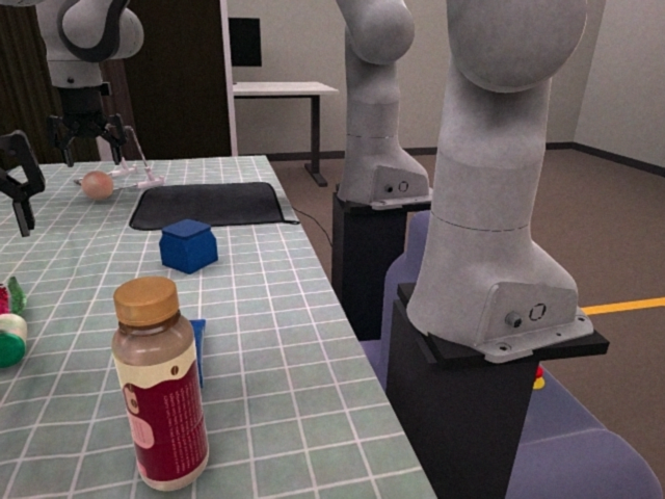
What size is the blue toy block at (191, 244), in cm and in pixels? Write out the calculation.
True size ~ 8.8 cm
Edge pixels: (161, 257), (214, 236)
Size in pixels = sqrt((214 - 161)**2 + (257 - 236)**2) = 57 px
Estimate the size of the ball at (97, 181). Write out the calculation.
True size ~ 6.1 cm
Edge pixels: (97, 170), (97, 199)
Size in pixels = 199 - 170 = 29 px
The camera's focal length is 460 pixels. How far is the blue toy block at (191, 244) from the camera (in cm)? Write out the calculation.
Depth = focal length * true size / size in pixels = 460 * 8.8 / 57 = 71.0 cm
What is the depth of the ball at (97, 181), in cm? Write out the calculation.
Depth = focal length * true size / size in pixels = 460 * 6.1 / 29 = 96.8 cm
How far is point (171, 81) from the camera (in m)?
1.664
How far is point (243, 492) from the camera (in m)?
0.362
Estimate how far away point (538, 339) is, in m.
0.525
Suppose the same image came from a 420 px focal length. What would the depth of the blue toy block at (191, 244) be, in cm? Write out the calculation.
Depth = focal length * true size / size in pixels = 420 * 8.8 / 57 = 64.8 cm
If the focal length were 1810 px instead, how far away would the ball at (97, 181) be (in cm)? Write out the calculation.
Depth = focal length * true size / size in pixels = 1810 * 6.1 / 29 = 380.7 cm
